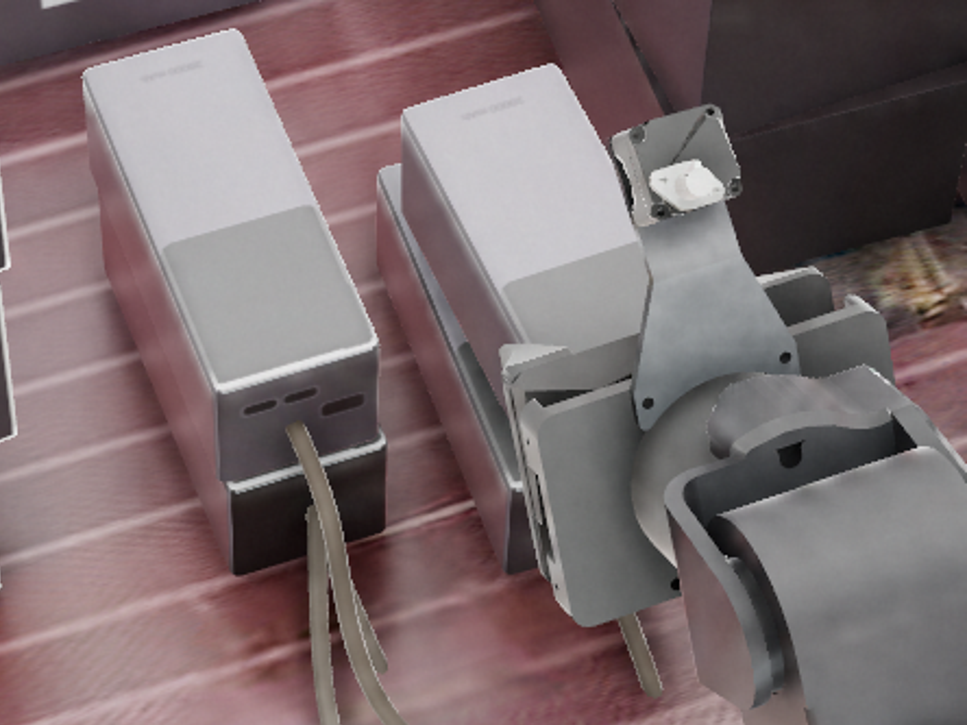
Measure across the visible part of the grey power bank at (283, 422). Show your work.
Actual size ~ 5.5 cm
Opposite edges: (206, 454), (378, 384)
Apparent size = sqrt((378 - 206)**2 + (454 - 384)**2) = 186 px
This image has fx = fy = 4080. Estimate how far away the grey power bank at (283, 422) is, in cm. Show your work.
Depth = focal length * actual size / apparent size = 4080 * 5.5 / 186 = 120.6 cm
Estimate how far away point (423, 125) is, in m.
1.210
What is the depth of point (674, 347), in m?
1.076
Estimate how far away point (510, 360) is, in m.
1.122
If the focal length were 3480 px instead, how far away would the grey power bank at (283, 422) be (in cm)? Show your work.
Depth = focal length * actual size / apparent size = 3480 * 5.5 / 186 = 102.9 cm
